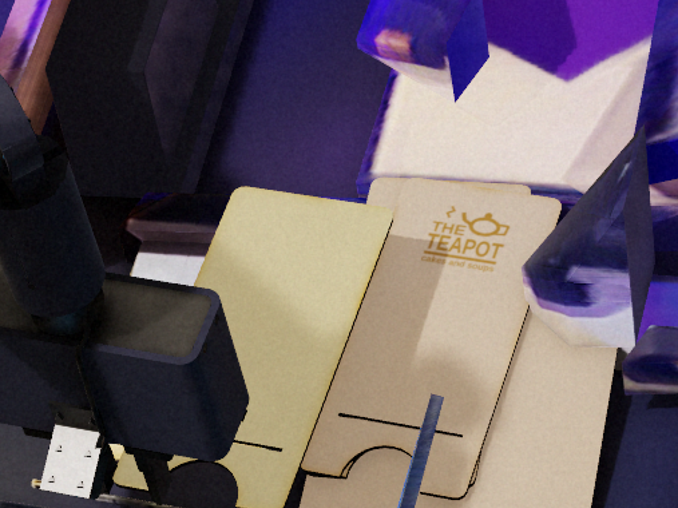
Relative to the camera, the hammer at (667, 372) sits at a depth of 5.1 ft.
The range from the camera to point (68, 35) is 5.6 ft.
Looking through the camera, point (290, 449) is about 5.0 ft away.
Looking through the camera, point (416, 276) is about 5.4 ft away.
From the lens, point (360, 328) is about 5.4 ft away.
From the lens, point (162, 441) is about 4.7 ft away.
